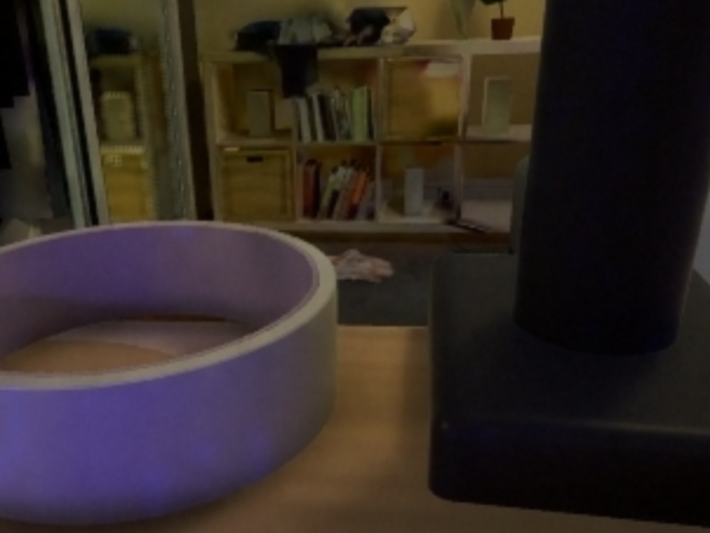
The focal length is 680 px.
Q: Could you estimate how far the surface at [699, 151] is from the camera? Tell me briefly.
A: Estimated at 114 millimeters.
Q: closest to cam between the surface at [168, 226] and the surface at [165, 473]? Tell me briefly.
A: Closer: the surface at [165, 473]
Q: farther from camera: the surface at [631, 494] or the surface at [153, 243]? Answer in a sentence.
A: That's the surface at [153, 243].
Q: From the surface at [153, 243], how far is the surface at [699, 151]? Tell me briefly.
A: 117 millimeters or so.
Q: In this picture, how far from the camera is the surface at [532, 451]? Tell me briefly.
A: About 103 millimeters.
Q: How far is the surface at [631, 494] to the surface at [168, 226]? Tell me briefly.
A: roughly 115 millimeters
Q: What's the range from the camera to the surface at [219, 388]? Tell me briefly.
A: 100 millimeters.
